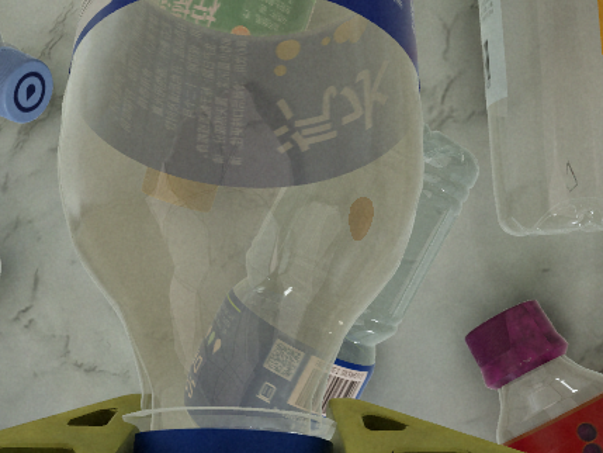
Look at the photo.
Give the depth of the point at (522, 317) relative to the camera. (Unit: inches) Number only.
9.6
Out of the point at (461, 44) and the clear plastic bottle at (551, 109), which one is the farther away?
point at (461, 44)
Need to know how much deeper the point at (66, 9) is than the point at (433, 307). (Unit: inches) Number only.
2.2
I'd like the distance from the camera to the point at (17, 321). (Unit: inches) Number only.
13.4
